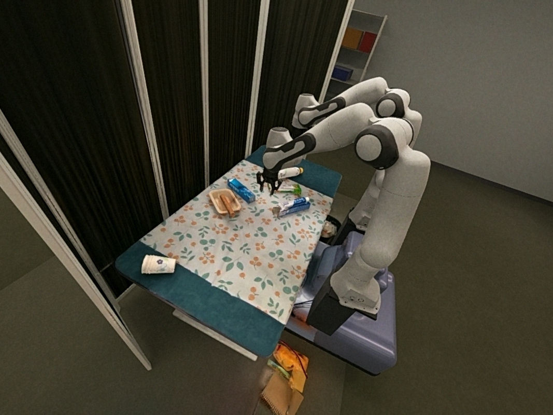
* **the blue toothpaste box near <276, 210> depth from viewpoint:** 123.6 cm.
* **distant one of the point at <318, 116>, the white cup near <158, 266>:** The point at <318, 116>.
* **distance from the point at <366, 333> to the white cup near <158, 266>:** 109.4 cm.
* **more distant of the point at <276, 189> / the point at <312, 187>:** The point at <312, 187>.
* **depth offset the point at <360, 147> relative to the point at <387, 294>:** -82.2 cm.
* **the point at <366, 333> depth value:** 117.6 cm.
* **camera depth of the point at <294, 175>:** 152.2 cm.
